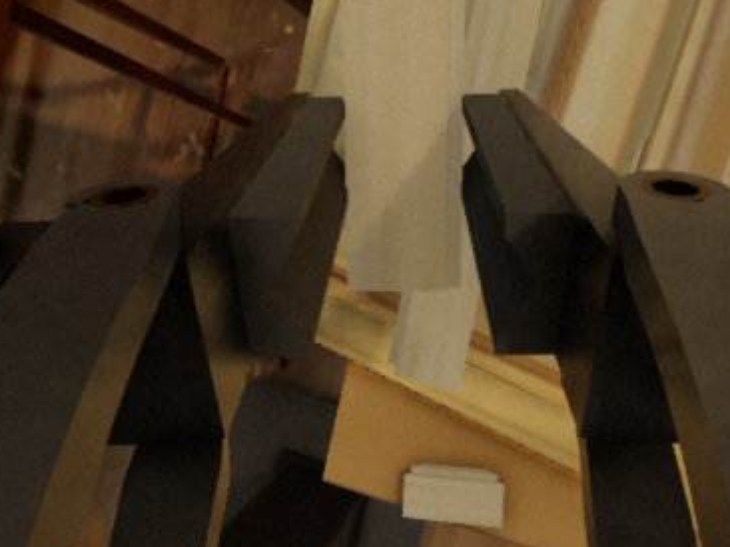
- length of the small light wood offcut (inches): 1.9
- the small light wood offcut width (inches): 1.0
